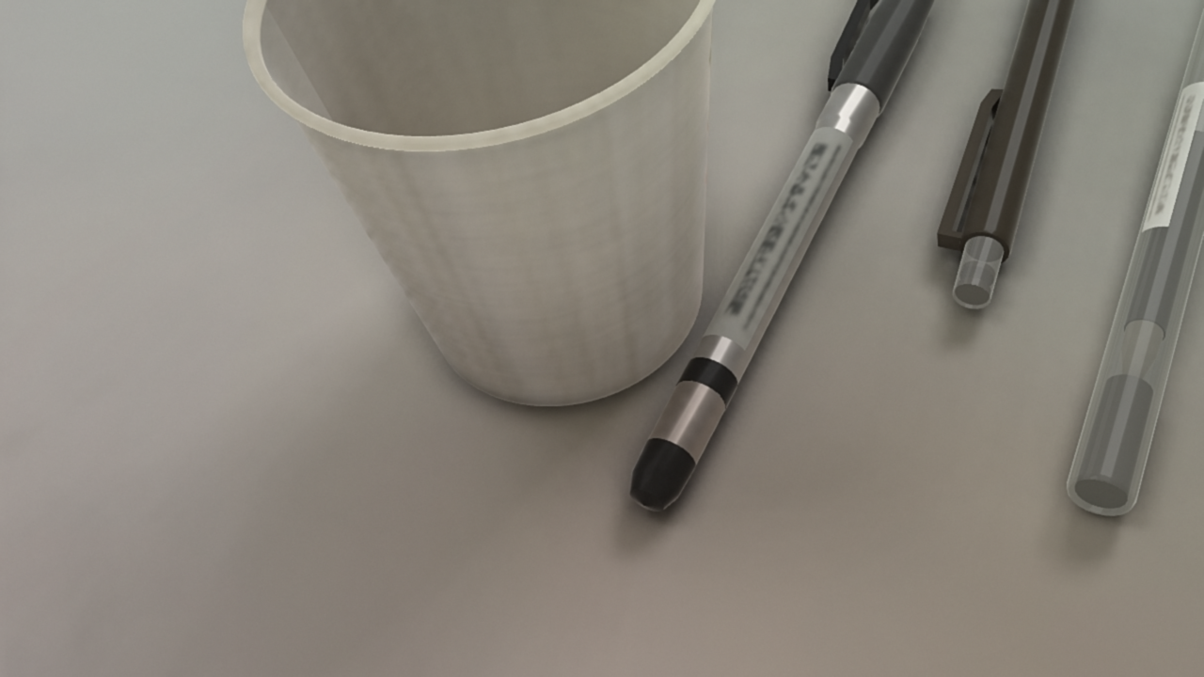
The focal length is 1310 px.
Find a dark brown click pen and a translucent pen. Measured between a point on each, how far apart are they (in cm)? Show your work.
Dark brown click pen: pixel (1048, 41), depth ≈ 25.1 cm
Translucent pen: pixel (1115, 468), depth ≈ 19.2 cm
Gap across the image ≈ 7.7 cm
Depth gap = 25.1 − 19.2 = 5.9 cm
Total distance = √(gap across the image² + depth gap²) = √(7.7² + 5.9²) = 9.7 cm
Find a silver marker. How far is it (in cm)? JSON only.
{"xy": [859, 96], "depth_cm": 24.8}
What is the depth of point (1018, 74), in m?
0.247
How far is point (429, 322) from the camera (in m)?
0.218
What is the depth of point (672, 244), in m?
0.204
